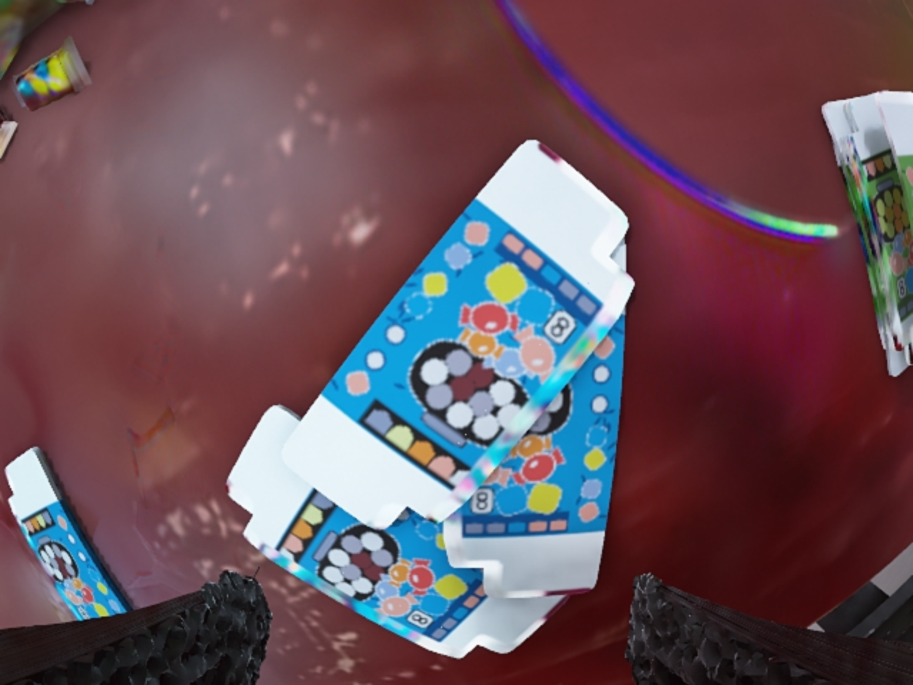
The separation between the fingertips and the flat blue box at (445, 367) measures 8 cm.
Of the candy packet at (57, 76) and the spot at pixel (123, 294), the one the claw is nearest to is the spot at pixel (123, 294).
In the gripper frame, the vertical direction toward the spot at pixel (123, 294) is up.
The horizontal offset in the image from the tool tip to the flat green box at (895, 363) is 22 cm right.
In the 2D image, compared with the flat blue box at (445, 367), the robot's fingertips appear lower.
